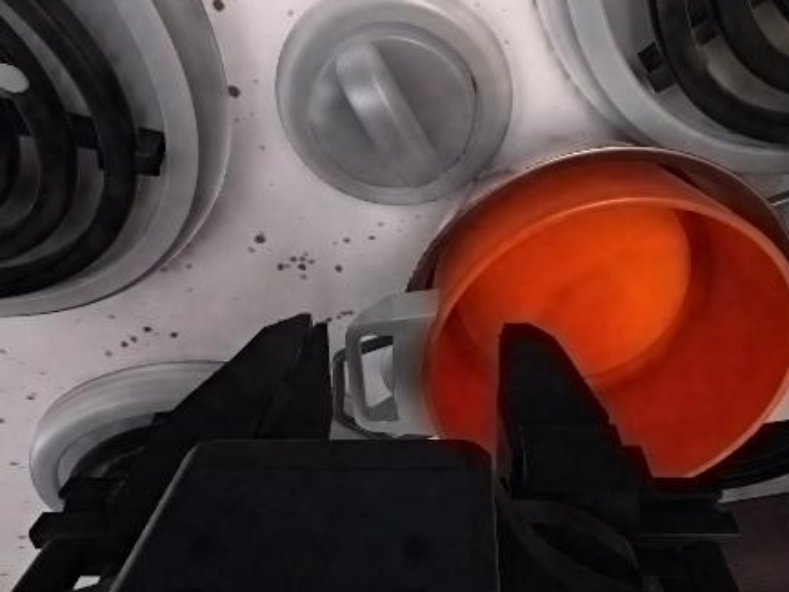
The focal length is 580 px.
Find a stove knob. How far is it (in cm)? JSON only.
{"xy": [409, 118], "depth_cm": 12.2}
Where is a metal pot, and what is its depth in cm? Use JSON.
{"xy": [733, 187], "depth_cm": 12.5}
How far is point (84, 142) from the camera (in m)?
0.124
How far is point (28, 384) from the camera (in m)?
0.189
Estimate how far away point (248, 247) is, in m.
0.161
